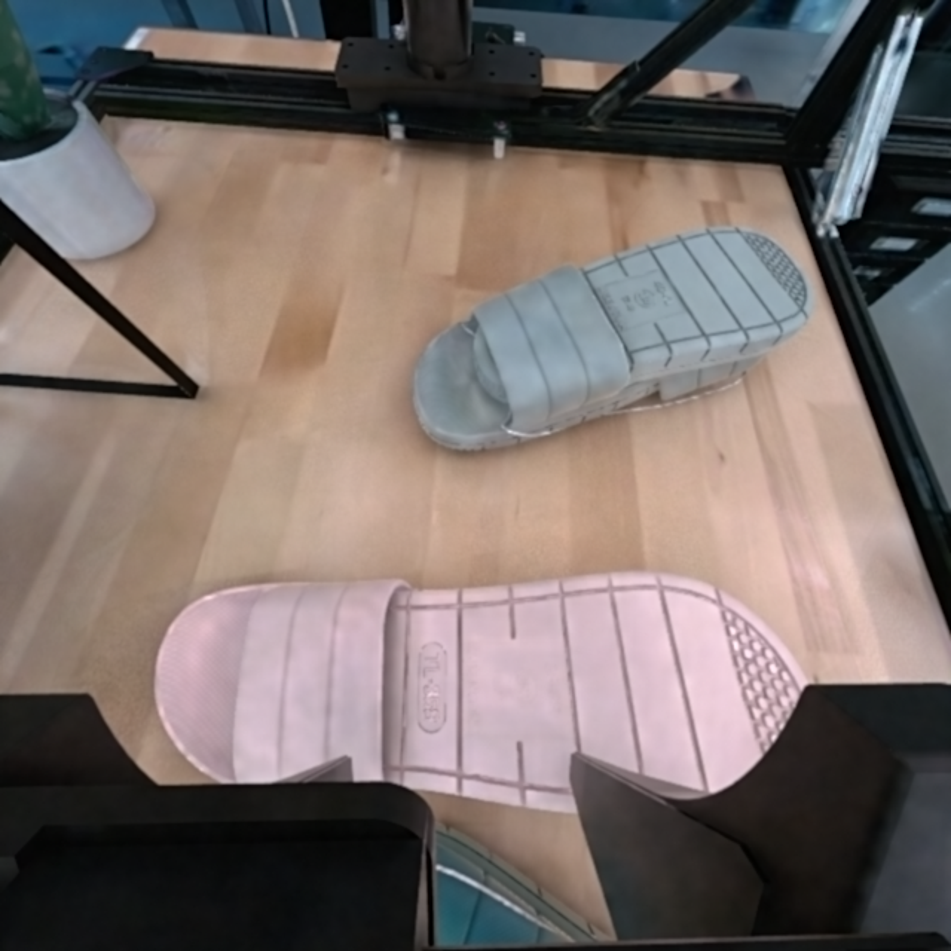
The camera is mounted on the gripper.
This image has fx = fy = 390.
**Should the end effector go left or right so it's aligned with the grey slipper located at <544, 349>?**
right

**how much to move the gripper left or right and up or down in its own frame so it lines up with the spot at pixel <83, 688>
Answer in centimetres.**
left: 21.2, down: 3.9

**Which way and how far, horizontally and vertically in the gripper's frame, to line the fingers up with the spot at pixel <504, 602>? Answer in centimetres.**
right: 2.0, up: 2.4

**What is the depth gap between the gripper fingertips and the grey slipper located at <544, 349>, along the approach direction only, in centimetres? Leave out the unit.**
14.5

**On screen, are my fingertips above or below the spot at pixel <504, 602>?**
below

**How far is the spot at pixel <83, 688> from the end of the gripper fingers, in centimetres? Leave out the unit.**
23.0

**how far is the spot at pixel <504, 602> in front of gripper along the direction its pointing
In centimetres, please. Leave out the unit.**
6.1

